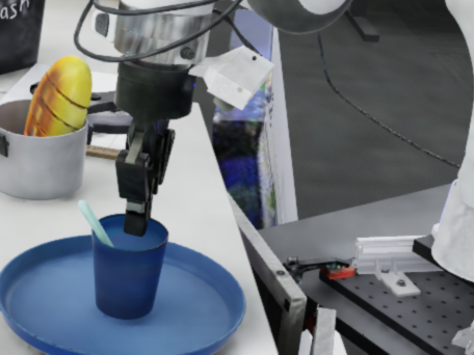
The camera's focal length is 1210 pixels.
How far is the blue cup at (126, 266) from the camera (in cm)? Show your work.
True size ≈ 6.6 cm
Opposite edges: (93, 266), (162, 266)
Size in pixels = 162 - 93 = 69 px
Distance = focal length × true size / size in pixels = 1210 × 6.6 / 69 = 115.7 cm
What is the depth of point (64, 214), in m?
1.395
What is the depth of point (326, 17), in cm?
106.4
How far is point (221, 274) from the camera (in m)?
1.257
